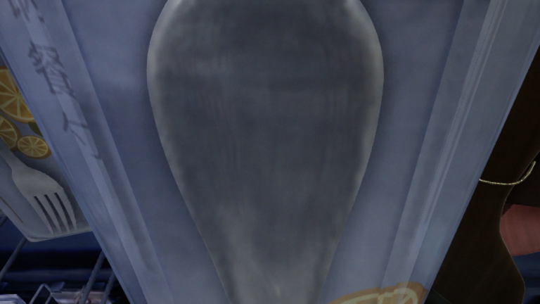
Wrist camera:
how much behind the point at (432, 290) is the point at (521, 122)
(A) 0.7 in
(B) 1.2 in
B
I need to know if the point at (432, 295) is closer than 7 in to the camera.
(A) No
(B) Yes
B
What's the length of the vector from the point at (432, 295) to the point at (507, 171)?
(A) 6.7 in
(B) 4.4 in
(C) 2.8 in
C
